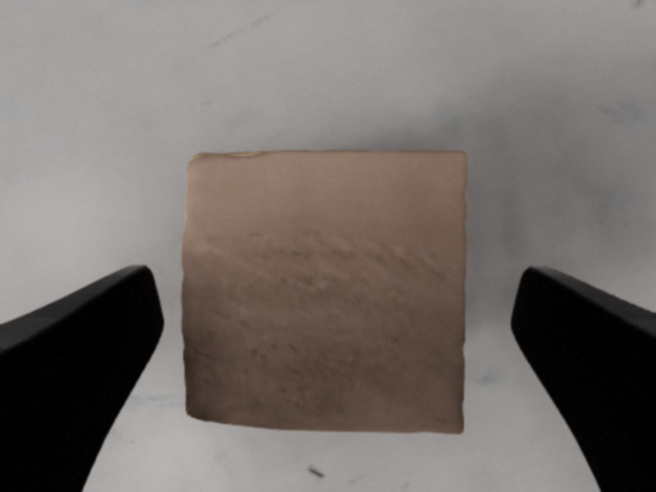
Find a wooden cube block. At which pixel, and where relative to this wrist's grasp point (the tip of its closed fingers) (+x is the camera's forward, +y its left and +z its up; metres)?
[305, 245], offset (-0.030, 0.007, 0.014)

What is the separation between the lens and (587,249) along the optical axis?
14.1 centimetres

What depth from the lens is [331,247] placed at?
0.271 feet

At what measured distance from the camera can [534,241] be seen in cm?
14.1

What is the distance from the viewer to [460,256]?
0.269 ft

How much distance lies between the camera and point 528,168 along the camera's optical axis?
0.14 metres

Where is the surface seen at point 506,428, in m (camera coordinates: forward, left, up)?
(0.142, -0.063, -0.064)

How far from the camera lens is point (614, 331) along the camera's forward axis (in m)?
0.08

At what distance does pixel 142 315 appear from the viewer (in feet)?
0.34

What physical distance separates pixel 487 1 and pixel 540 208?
0.242ft

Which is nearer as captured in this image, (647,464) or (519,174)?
(647,464)

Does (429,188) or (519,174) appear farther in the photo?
(519,174)

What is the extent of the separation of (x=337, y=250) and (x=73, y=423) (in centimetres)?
6.1

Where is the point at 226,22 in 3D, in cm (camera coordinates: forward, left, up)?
(14.3, 3.6, 7.9)

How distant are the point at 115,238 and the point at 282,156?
93 millimetres

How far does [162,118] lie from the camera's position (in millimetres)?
144

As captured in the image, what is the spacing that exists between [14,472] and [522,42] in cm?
17.5
